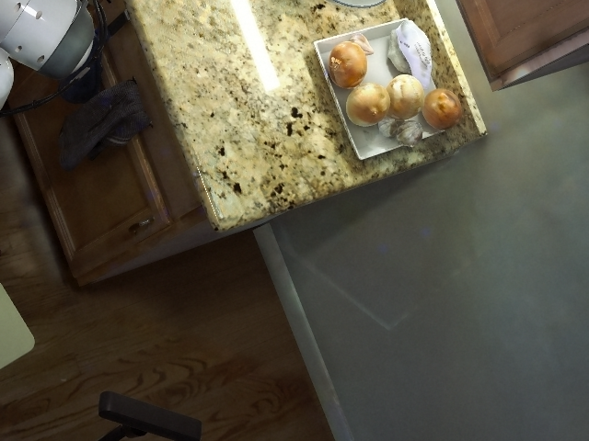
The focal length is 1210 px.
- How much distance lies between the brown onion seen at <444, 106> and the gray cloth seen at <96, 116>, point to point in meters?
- approx. 0.74 metres
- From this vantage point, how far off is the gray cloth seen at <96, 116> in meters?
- approx. 2.56 metres
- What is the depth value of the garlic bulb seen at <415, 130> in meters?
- approx. 2.58 metres
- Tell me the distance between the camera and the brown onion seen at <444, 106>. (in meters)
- approx. 2.61 metres
